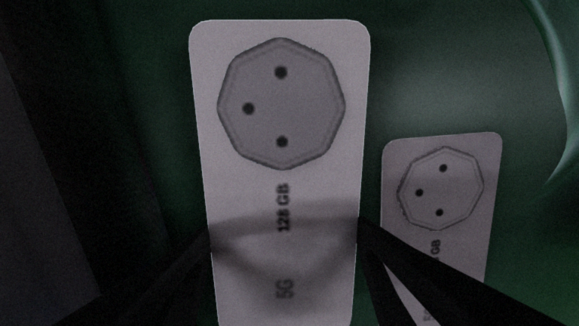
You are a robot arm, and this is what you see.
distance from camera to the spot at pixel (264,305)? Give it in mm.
about 123 mm
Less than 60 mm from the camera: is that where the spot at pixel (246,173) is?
no
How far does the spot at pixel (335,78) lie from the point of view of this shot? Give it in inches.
about 3.7 in
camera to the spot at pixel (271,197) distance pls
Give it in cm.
about 10.8 cm
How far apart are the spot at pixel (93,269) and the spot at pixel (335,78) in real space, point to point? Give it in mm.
about 128 mm
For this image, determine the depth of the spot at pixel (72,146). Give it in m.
about 0.090 m
